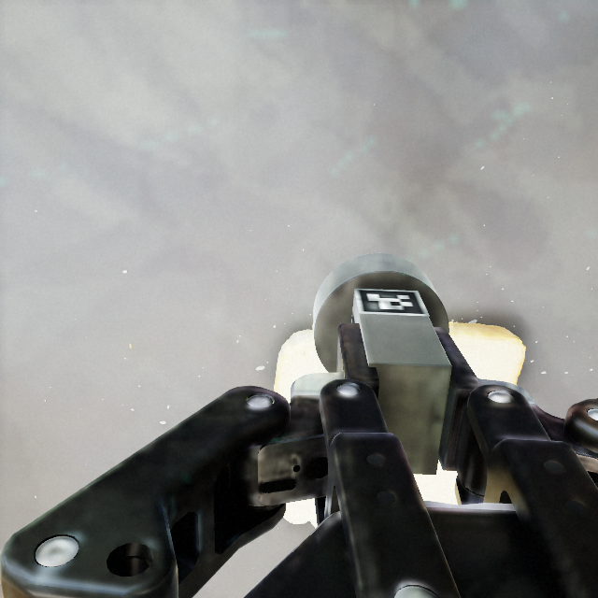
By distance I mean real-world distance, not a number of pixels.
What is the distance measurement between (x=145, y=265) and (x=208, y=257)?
0.026 m

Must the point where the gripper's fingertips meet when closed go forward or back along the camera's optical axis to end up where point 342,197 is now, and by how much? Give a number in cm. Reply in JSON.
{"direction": "forward", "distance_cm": 6.7}

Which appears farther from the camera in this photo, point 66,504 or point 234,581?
point 234,581

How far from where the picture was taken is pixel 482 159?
0.233 m

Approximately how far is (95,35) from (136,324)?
0.371 ft

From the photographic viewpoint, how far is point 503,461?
0.332 feet

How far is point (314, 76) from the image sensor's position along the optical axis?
0.223 metres

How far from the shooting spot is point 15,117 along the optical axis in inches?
9.07

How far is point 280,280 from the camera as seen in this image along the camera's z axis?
0.824 feet

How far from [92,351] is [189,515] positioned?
0.576 ft

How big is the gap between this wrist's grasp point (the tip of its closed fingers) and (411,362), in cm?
3.2

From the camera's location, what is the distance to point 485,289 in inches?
9.87

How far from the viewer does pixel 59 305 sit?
257 mm

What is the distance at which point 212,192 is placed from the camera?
0.784ft

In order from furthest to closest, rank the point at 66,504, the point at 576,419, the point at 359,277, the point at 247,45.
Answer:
the point at 247,45, the point at 359,277, the point at 576,419, the point at 66,504

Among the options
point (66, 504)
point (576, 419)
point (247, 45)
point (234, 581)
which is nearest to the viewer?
point (66, 504)

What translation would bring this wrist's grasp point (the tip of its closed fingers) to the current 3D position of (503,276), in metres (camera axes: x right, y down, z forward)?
(0.058, -0.025, 0.077)

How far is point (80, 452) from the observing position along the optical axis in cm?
28.2

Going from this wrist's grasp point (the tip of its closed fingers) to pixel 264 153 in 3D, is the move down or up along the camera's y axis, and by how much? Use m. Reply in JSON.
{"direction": "up", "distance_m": 0.071}

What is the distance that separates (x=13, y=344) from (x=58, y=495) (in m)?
0.079

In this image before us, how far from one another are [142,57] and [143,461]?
170 mm

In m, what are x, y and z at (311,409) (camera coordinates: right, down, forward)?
(0.003, 0.023, 0.128)

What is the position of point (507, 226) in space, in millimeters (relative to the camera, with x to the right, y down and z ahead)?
(83, -29, 242)

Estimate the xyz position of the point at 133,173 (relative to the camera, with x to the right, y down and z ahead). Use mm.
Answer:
(-64, -49, 237)

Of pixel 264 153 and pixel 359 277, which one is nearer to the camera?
pixel 359 277
